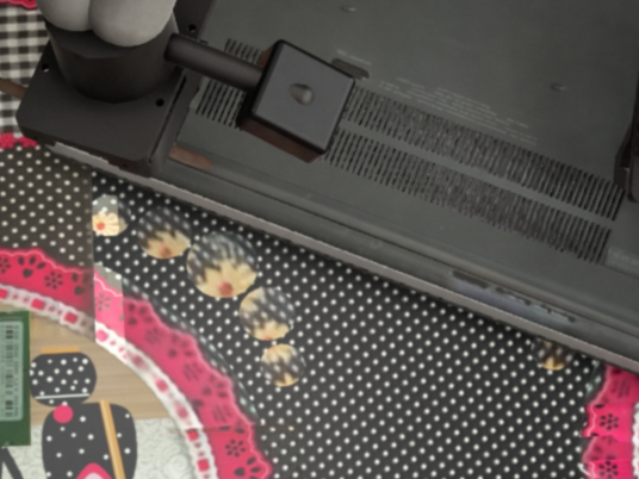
The grey laptop located at <346, 256> has a depth from the camera of 1.5 m.
The range from the camera to pixel <279, 143> is 1.4 m.
The depth of pixel <13, 39> is 1.6 m.
Pixel <599, 217> appears at a camera distance of 1.5 m.
Pixel <476, 316> is at a depth of 1.5 m.
Pixel <61, 380> has a depth from the camera of 1.5 m.
